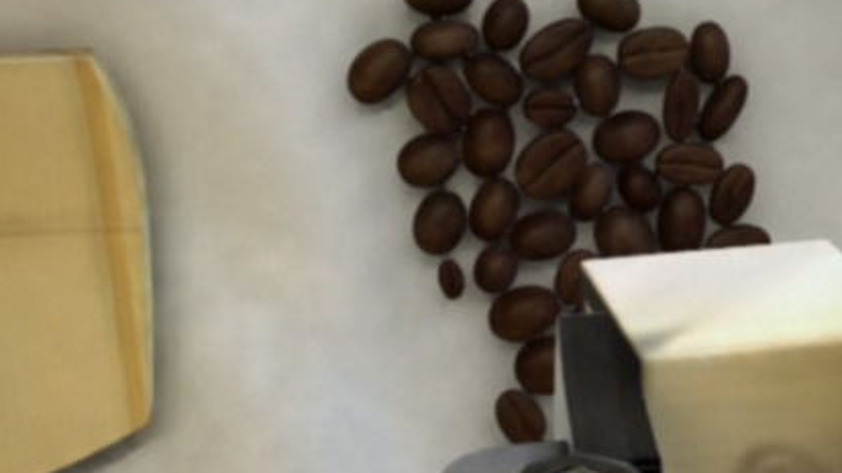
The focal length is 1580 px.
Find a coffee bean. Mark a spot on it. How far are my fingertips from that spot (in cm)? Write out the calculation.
Where the fingertips would meet: pixel (746, 401), depth ≈ 17.1 cm
Coffee bean: pixel (726, 92), depth ≈ 24.4 cm
Forward = object depth - fingertip depth = 24.4 - 17.1 = 7.3 cm
Right of the fingertips ≈ 1.1 cm
Down from the fingertips ≈ -4.2 cm
Total distance = √(forward² + right² + down²) = √(7.3² + 1.1² + (-4.2)²) = 8.5 cm
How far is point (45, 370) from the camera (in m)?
0.245
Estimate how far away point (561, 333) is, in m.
0.161
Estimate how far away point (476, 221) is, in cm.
24.7
